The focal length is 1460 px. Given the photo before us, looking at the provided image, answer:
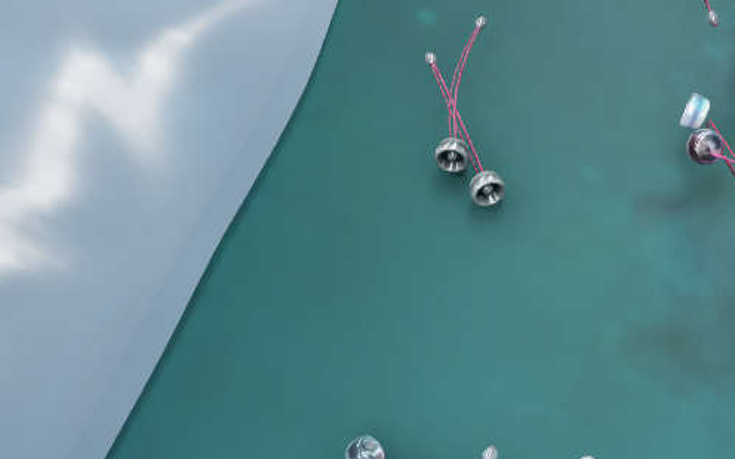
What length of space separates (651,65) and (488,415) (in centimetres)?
10.5

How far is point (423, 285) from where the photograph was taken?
297mm

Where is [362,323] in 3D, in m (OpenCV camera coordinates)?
(-0.001, 0.019, 0.291)

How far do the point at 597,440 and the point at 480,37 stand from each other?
11.4 cm

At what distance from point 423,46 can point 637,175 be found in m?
0.06

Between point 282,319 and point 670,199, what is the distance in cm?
8.7

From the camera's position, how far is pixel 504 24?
0.35m

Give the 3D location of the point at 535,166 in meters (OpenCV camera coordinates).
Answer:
(0.037, -0.014, 0.317)

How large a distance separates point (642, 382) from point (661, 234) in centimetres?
3.8

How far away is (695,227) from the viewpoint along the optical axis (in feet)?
1.00

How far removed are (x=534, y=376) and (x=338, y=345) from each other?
3.9cm

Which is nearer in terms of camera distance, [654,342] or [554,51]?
[654,342]

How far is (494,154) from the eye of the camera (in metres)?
0.32

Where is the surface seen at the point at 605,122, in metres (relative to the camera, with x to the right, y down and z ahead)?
(0.053, -0.024, 0.325)

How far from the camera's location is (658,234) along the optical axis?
30.3 cm

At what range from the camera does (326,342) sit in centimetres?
28.8

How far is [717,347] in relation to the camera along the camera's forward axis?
28.3 centimetres

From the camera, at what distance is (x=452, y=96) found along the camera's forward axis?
13.06 inches

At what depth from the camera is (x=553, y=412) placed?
0.902ft
